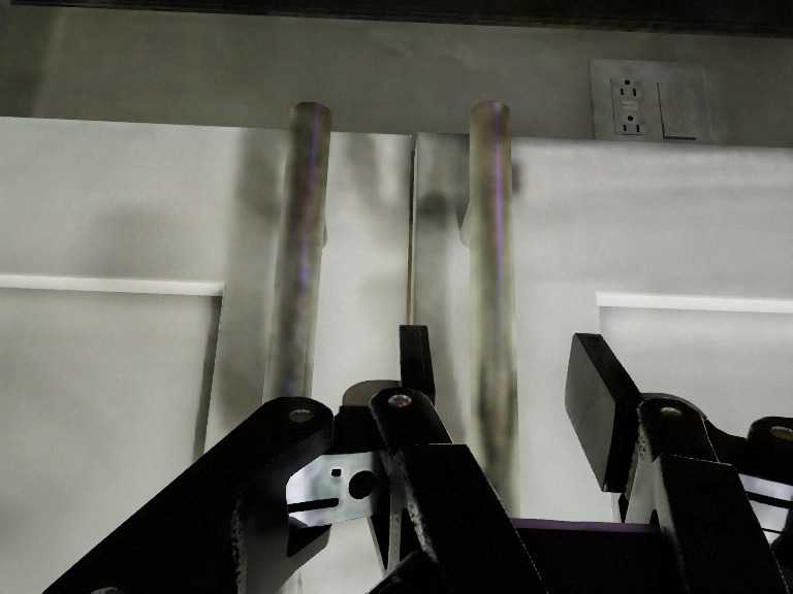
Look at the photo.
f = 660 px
Query: Going 1 in along the direction the fingers point: short of point <785, 191> still? (Y/N)
Result: Y.
Query: Left/right offset of point <580, 326> with respect to the end effector?
Result: Around 1.3 in to the right.
Query: How does the arm need to move the fingertips, in the gripper frame, to reach point <82, 264>?
Result: Point <82, 264> is 4.8 in to the left, 0.5 in up and 1.6 in forward.
